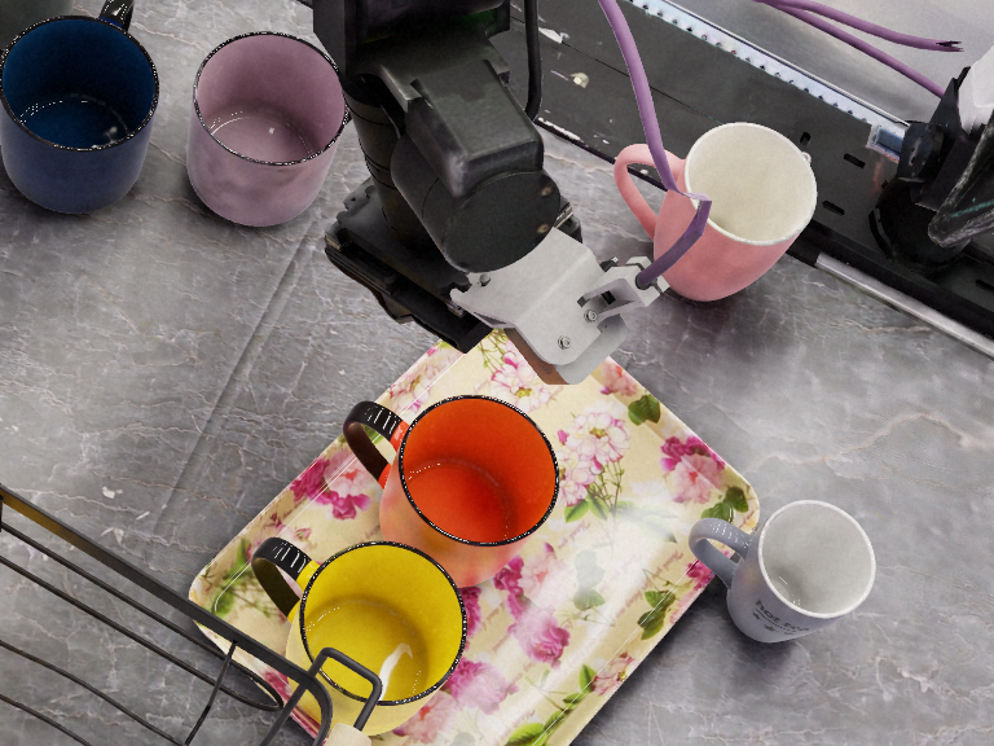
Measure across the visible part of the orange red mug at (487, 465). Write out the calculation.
Physical size ≈ 10.4 cm
Opposite edges: (379, 508), (549, 441)
Size in pixels = √((549 − 379)² + (508 − 441)²) = 183 px
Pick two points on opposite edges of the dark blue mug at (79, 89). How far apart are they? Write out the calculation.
Physical size ≈ 11.5 cm
Opposite edges: (79, 15), (79, 213)
Size in pixels = 213 − 15 = 198 px
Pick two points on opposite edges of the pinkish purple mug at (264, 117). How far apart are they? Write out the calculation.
Physical size ≈ 11.6 cm
Opposite edges: (220, 216), (300, 37)
Size in pixels = √((300 − 220)² + (216 − 37)²) = 196 px
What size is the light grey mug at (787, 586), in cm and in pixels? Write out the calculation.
Physical size ≈ 7.6 cm
Opposite edges: (774, 511), (797, 637)
Size in pixels = √((797 − 774)² + (637 − 511)²) = 128 px
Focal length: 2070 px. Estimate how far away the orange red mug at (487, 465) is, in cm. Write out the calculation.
Distance from the camera = focal length × physical size ÷ size in pixels = 2070 × 10.4 ÷ 183 = 117.6 cm
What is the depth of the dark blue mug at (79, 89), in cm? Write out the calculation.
Distance from the camera = focal length × physical size ÷ size in pixels = 2070 × 11.5 ÷ 198 = 120.2 cm
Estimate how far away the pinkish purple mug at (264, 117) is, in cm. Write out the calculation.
Distance from the camera = focal length × physical size ÷ size in pixels = 2070 × 11.6 ÷ 196 = 122.5 cm
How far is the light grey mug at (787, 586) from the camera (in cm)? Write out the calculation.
Distance from the camera = focal length × physical size ÷ size in pixels = 2070 × 7.6 ÷ 128 = 122.9 cm
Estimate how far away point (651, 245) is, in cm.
131.0
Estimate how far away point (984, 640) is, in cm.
125.1
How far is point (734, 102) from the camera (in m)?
1.363
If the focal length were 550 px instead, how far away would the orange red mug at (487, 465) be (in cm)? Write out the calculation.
Distance from the camera = focal length × physical size ÷ size in pixels = 550 × 10.4 ÷ 183 = 31.3 cm
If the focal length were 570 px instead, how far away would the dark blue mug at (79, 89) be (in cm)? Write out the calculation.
Distance from the camera = focal length × physical size ÷ size in pixels = 570 × 11.5 ÷ 198 = 33.1 cm
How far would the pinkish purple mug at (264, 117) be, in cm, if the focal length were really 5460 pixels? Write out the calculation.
Distance from the camera = focal length × physical size ÷ size in pixels = 5460 × 11.6 ÷ 196 = 323.1 cm
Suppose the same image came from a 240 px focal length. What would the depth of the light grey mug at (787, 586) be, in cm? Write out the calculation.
Distance from the camera = focal length × physical size ÷ size in pixels = 240 × 7.6 ÷ 128 = 14.2 cm
